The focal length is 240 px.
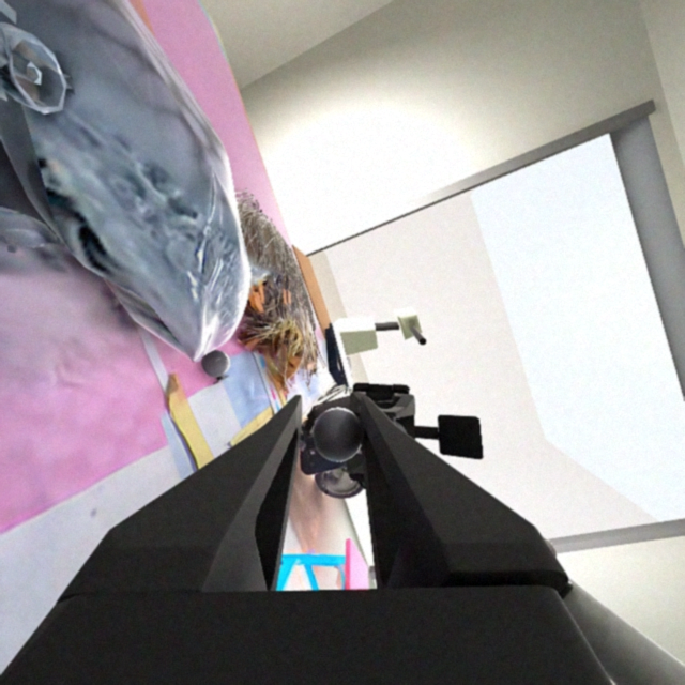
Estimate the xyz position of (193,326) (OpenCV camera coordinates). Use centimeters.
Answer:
(-8.5, -0.9, 13.5)

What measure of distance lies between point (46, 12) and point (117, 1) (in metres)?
0.048

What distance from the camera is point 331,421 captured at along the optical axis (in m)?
0.106

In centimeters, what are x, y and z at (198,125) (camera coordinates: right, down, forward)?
(-9.6, -14.4, 15.7)

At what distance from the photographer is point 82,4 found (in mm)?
113

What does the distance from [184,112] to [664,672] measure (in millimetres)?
724

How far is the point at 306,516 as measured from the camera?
156.5 cm

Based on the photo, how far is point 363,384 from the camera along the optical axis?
10.79 inches

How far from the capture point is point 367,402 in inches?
3.96

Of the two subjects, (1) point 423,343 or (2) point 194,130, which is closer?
(2) point 194,130

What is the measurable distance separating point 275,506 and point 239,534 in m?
0.045

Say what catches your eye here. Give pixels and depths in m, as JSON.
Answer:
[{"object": "dark flat slab", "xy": [330, 353], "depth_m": 0.570}, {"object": "grey dome cap", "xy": [339, 423], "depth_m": 0.105}]

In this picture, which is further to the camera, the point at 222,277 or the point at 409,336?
the point at 409,336

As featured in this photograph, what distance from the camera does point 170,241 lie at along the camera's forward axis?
132 mm

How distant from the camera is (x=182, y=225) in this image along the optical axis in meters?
0.136

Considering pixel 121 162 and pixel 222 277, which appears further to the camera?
pixel 222 277

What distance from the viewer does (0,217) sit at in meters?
0.098

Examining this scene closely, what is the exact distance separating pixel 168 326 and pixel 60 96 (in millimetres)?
107
